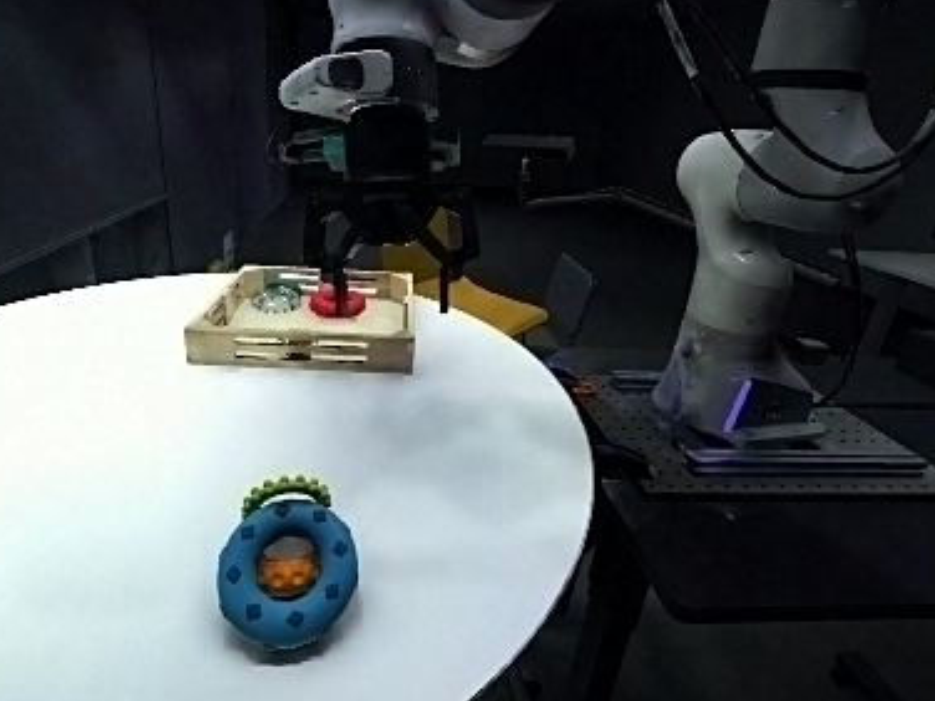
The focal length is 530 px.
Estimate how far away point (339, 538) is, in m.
0.379
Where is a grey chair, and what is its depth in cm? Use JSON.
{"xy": [578, 284], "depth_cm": 218.9}
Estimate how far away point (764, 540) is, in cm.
60.6
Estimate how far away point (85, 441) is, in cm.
54.3
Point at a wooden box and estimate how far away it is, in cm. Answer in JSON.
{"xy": [391, 321], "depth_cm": 87.1}
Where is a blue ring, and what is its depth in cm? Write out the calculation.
Location: (339, 548)
Edges: (216, 574), (357, 574)
Span in the image = 357 - 216 = 141 px
Physical span ~ 9.4 cm
Distance from the camera = focal length * physical span / span in the image = 530 * 9.4 / 141 = 35.3 cm
